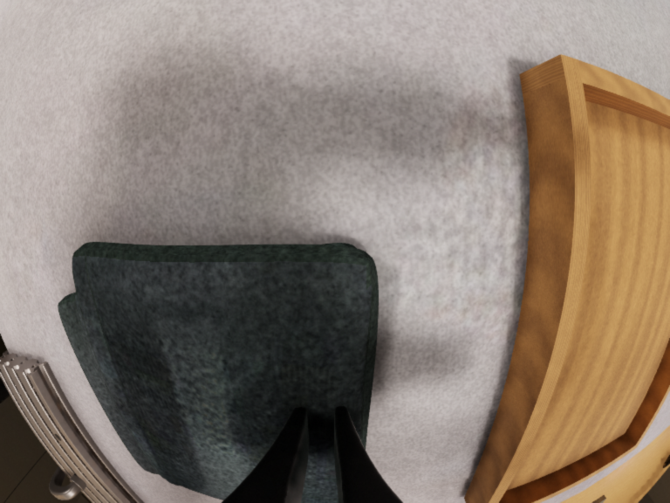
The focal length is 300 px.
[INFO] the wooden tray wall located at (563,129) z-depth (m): 0.066
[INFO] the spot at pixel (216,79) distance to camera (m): 0.084
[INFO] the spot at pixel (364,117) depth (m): 0.088
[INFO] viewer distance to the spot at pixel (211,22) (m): 0.078
